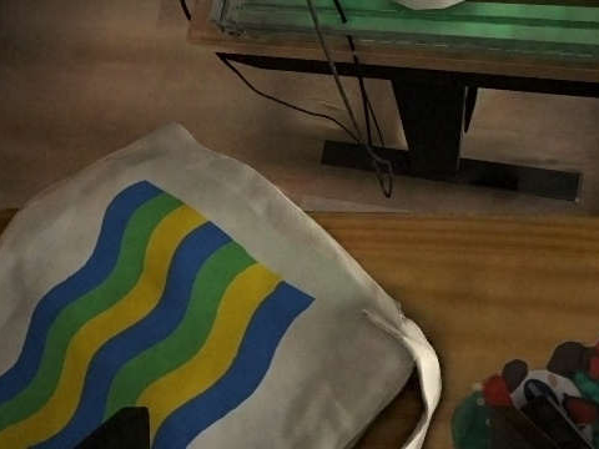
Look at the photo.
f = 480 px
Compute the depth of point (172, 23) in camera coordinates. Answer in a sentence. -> Measured from the camera, point (172, 23) is 61.1 inches away.
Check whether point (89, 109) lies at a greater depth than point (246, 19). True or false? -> True.
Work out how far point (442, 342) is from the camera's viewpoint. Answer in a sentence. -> The distance between the lens and point (442, 342) is 10.9 inches.
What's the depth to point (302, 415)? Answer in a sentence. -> From the viewpoint of this photo, point (302, 415) is 11.4 inches away.
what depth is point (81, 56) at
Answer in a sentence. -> From the lens, point (81, 56) is about 64.6 inches away.
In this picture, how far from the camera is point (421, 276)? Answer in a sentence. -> The camera sees point (421, 276) at a depth of 11.3 inches.
